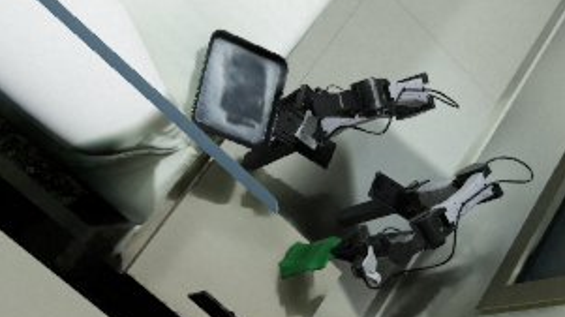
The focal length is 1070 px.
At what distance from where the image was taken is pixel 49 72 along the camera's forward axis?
2280 millimetres

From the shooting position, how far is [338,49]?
3.461 m

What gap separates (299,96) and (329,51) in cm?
96.9

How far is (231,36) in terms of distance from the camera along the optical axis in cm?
254.7

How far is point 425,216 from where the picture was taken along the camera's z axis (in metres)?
2.494

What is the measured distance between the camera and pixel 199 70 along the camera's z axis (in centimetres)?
257.7

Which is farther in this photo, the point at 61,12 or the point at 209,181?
the point at 209,181

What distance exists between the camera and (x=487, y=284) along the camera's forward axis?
9.338 feet

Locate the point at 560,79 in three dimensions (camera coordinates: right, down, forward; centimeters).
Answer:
(90.8, -25.9, 346.7)

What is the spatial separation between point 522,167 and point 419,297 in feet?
1.669

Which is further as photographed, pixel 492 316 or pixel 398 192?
pixel 398 192

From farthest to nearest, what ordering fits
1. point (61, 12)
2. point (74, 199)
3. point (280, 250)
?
1. point (280, 250)
2. point (74, 199)
3. point (61, 12)

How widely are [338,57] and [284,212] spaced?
56.1 cm

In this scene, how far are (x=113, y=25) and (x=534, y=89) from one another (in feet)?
5.636

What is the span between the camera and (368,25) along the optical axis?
3.537 m

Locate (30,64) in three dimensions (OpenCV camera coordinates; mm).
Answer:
(-518, -192, 2271)

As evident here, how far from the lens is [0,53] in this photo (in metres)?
2.260
